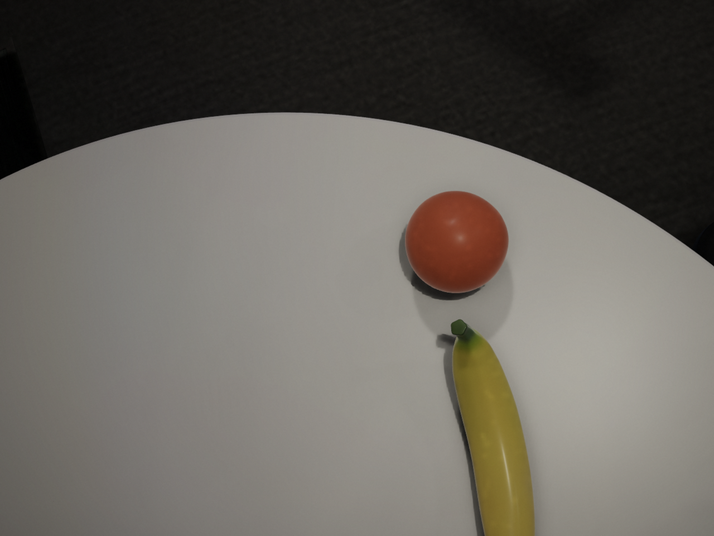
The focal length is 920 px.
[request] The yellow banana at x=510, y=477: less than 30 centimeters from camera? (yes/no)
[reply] no
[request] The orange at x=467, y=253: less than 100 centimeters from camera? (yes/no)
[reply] yes
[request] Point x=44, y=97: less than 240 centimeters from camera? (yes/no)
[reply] yes
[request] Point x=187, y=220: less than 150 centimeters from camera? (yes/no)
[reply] yes
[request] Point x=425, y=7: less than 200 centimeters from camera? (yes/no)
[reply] yes
